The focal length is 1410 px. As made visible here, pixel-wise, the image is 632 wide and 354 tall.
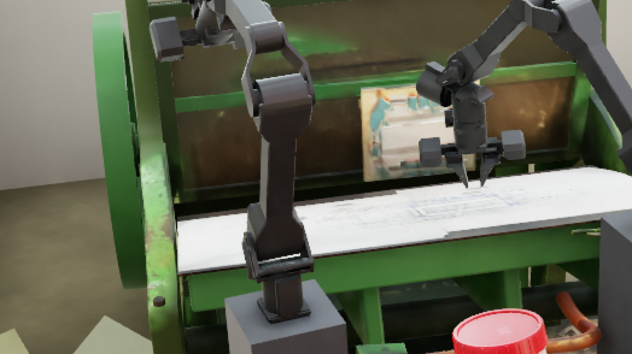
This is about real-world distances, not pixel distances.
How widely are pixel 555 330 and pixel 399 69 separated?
40.91 inches

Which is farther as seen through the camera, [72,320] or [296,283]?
[72,320]

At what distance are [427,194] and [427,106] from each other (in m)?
0.249

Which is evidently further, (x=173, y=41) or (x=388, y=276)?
(x=388, y=276)

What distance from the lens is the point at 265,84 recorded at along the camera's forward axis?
1.781 m

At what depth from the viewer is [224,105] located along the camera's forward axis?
289.2 centimetres

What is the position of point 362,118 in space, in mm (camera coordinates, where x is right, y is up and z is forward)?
(97, 122, 2944)

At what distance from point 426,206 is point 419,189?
22.6 centimetres

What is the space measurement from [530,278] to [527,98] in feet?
3.249

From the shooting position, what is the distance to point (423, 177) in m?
3.206

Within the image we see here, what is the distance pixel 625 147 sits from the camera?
215.2cm

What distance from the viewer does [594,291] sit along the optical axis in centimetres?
297.7

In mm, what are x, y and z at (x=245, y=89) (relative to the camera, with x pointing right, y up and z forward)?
(-91, 112, 1805)

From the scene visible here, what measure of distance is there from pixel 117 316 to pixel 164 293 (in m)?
1.361

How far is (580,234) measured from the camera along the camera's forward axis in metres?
2.324

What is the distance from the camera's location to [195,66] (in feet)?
9.294

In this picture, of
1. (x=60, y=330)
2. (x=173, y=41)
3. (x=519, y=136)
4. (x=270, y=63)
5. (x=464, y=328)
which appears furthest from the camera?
(x=60, y=330)

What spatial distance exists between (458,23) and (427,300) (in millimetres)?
587

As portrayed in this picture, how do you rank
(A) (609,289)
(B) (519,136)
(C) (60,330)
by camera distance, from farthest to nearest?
1. (C) (60,330)
2. (B) (519,136)
3. (A) (609,289)

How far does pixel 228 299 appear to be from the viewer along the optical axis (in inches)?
81.08

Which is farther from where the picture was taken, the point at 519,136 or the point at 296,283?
the point at 519,136

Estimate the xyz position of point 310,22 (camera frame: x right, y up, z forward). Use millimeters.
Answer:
(-11, 310, 2812)

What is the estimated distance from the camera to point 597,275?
2581 millimetres
